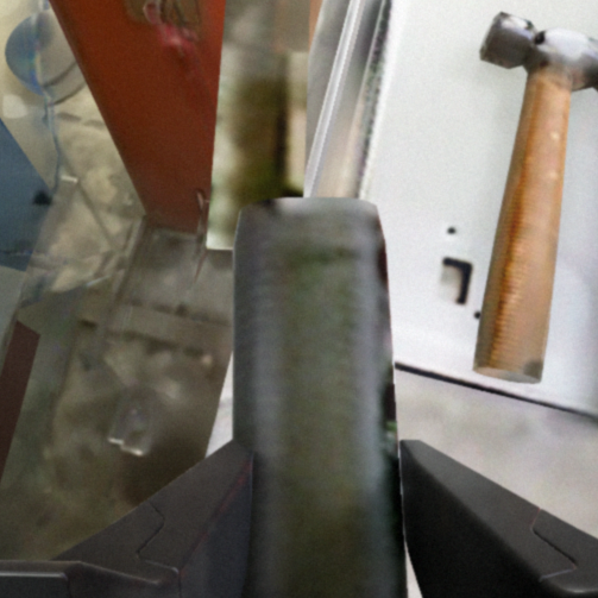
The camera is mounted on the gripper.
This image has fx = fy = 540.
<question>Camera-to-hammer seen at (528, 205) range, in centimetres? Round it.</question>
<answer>26 cm</answer>
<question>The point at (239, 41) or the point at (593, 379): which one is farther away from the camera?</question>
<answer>the point at (593, 379)</answer>
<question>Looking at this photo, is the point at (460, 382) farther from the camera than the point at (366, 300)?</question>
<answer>yes</answer>
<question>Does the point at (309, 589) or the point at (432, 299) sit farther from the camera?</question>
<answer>the point at (432, 299)</answer>
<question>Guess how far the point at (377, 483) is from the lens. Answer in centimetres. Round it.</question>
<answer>10 cm</answer>
